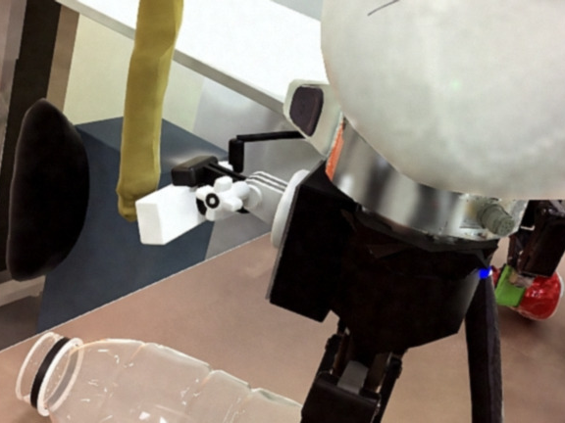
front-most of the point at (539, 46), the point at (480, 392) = The point at (539, 46)
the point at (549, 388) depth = 69.3 centimeters
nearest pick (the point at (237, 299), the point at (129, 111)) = The point at (237, 299)
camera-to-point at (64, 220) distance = 177.8 centimeters
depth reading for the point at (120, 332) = 60.1 centimeters
